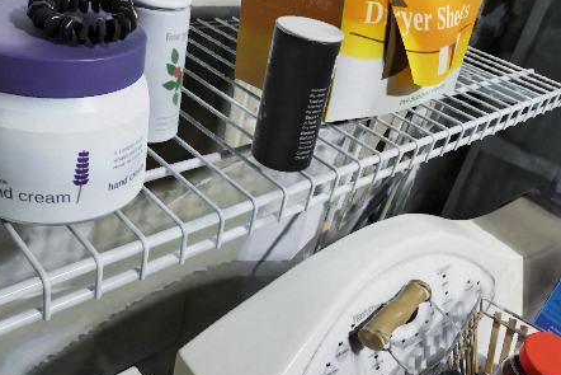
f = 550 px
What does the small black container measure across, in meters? I'd say 0.039 metres.
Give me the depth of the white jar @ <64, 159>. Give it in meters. 0.247 metres, roughly.
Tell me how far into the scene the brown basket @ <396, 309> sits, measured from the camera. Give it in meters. Roughly 0.535 metres.
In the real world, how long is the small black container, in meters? My estimate is 0.094 metres.
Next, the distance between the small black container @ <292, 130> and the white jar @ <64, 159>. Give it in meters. About 0.136 metres.
